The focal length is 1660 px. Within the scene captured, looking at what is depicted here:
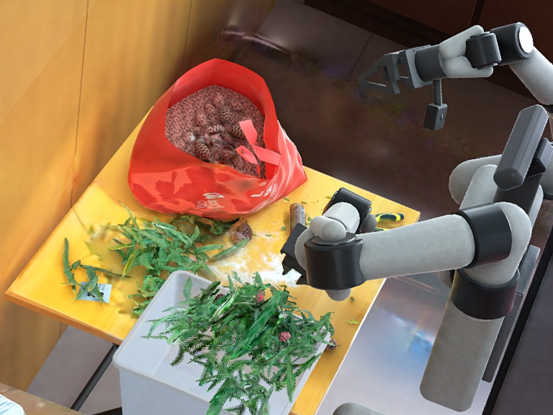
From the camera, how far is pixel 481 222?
7.851ft

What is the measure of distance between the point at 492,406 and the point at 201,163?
69.6cm

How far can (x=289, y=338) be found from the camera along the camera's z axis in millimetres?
2759

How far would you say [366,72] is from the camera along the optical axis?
2.788 m

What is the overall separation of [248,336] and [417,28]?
191.7 cm

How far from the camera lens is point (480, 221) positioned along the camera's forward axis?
2.394 m

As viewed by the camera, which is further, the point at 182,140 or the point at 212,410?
the point at 182,140

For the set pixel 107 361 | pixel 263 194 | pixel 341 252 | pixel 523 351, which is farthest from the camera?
pixel 107 361

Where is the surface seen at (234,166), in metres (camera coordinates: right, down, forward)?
(-0.080, -0.079, 3.156)

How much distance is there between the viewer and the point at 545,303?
2620 millimetres

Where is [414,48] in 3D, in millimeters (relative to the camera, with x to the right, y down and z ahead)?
(231, -266, 2776)

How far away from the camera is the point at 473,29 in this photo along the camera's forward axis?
275.2 cm

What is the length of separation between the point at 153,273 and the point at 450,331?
0.647 metres

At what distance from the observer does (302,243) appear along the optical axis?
242.3 cm

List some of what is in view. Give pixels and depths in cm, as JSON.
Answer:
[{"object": "green branches", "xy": [264, 323], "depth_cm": 270.2}, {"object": "red shopping bag", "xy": [217, 184], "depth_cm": 309.2}, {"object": "bushy green branch", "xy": [159, 282], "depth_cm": 304.0}]

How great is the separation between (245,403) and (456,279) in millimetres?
418

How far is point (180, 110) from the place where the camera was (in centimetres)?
325.0

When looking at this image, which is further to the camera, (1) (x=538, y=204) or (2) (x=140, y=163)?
(2) (x=140, y=163)
